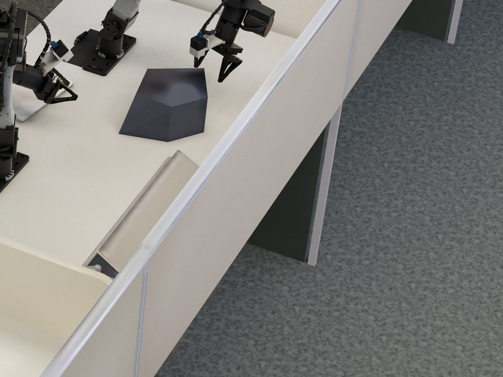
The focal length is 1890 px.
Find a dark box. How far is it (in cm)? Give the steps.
Position in the image: (174, 112)
Endpoints: (133, 99), (206, 107)
Size in pixels = sqrt((206 - 133)^2 + (107 - 99)^2) = 73 px
Physical size ≈ 18.4 cm
Distance = focal length * physical size / size in pixels = 1890 * 18.4 / 73 = 476.4 cm
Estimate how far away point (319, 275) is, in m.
5.58
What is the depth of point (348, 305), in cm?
548.6
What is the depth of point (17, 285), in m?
4.10
